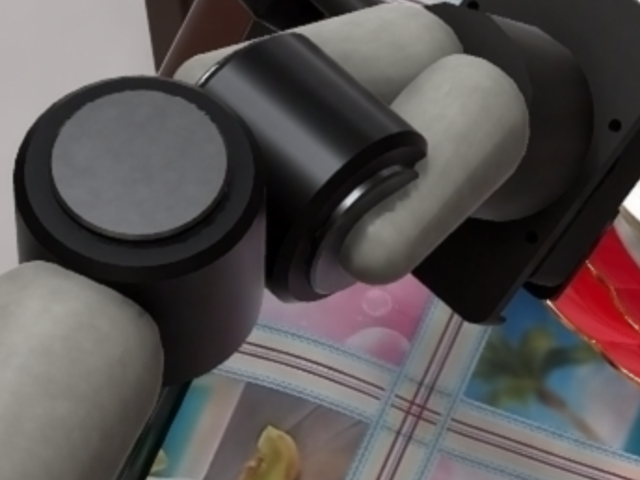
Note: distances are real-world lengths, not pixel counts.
From pixel (x=337, y=296) to pixel (x=490, y=352) it is 0.2 ft.
From pixel (x=627, y=159) to pixel (x=309, y=294) it is 0.4 ft.
From pixel (x=45, y=307) to pixel (x=514, y=426) it is 1.3 ft.
The z-distance from the camera to pixel (x=45, y=307) is 3.7 ft.
The range from the camera to pixel (x=490, y=352) is 5.0 ft.
